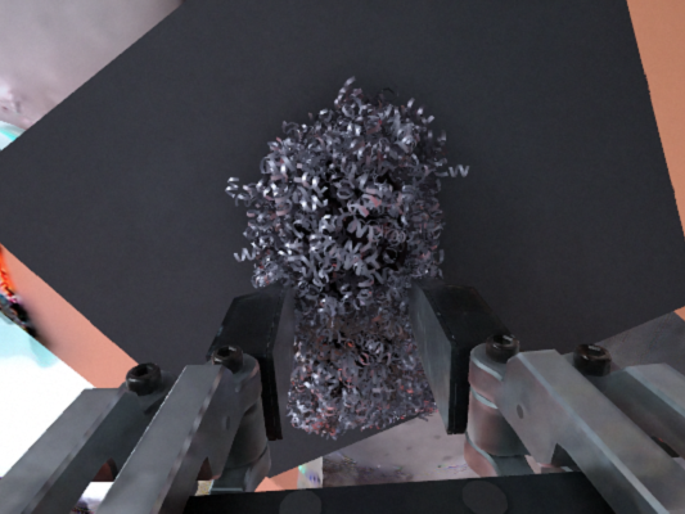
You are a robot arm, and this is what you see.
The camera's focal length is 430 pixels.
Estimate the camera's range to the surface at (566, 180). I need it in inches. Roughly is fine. I'd say 6 inches.
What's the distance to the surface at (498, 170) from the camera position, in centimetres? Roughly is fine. I'd estimate 15 centimetres.
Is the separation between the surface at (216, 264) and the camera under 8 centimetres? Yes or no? No
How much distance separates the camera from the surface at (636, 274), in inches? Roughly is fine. Close to 7 inches.
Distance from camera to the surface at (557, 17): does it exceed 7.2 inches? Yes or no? No
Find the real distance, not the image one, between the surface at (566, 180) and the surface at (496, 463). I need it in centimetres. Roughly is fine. ~11 centimetres
